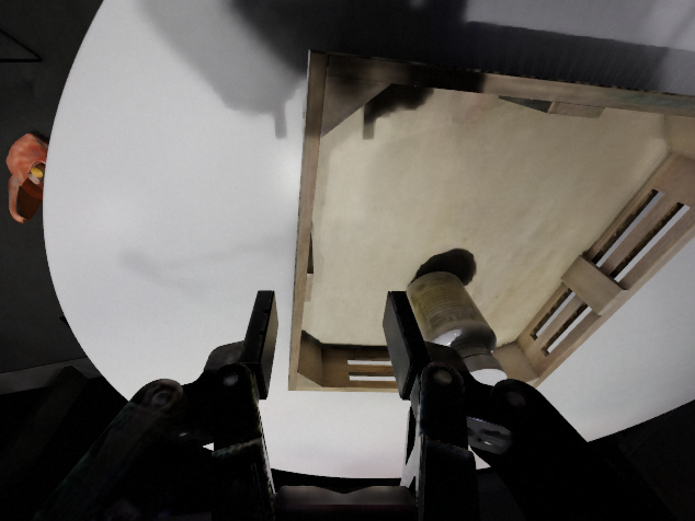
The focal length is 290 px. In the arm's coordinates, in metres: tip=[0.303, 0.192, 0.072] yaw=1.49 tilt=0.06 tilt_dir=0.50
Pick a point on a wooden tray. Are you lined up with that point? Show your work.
Wooden tray: at (527, 145)
Going straight down, the gripper lands at: (319, 191)
Gap right in the picture ≈ 0.151 m
Gap up in the picture ≈ 0.033 m
Picture right, in the arm's axes = (cos(yaw), sin(yaw)) = (cos(1.49), sin(1.49)) = (0.081, 0.997)
Picture up, in the arm's axes = (-sin(yaw), cos(yaw)) = (-0.997, 0.081)
Move = gap right * picture right + gap up * picture up = 0.151 * (0.081, 0.997) + 0.033 * (-0.997, 0.081) = (-0.021, 0.153) m
New position = tip + move = (0.303, 0.192) + (-0.021, 0.153) = (0.282, 0.345) m
Length of the move = sqrt((-0.021)^2 + 0.153^2) = 0.154 m
Lined up (within 0.02 m)? 0.154 >= 0.02, so no
